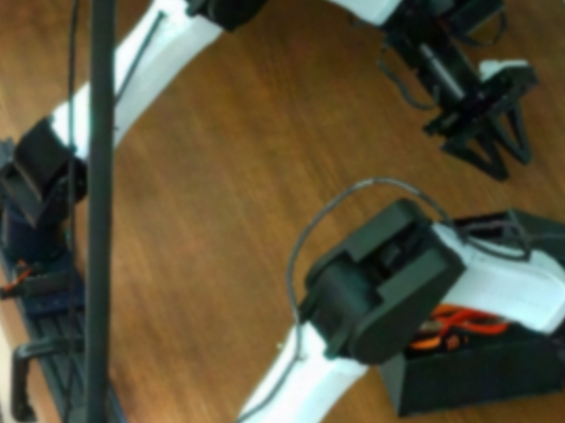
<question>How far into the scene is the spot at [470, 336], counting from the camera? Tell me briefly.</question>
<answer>9 feet.</answer>
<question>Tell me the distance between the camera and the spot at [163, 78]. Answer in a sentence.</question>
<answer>It's roughly 9 feet from the lens.</answer>
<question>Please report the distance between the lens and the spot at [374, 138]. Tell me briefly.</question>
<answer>Looks like 10 feet.</answer>
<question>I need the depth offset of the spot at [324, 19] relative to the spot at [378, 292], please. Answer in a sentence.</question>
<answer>The gap is 3 feet.</answer>
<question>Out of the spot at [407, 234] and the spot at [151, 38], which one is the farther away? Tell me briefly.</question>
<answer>The spot at [151, 38], by depth.</answer>
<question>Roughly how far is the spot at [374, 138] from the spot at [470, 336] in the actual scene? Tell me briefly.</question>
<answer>approx 1 foot</answer>
